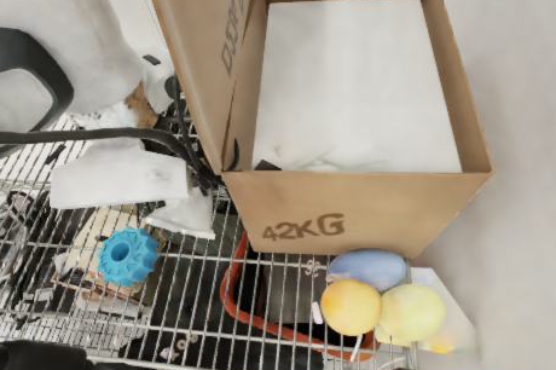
Grasp planning: width of the blue scalloped ring located at (x=138, y=249)? Answer in a sentence.
That'd be about 7.8 cm.

Estimate depth: the blue scalloped ring located at (x=138, y=249). Answer in a sentence.
The blue scalloped ring located at (x=138, y=249) sits about 43.8 cm away.

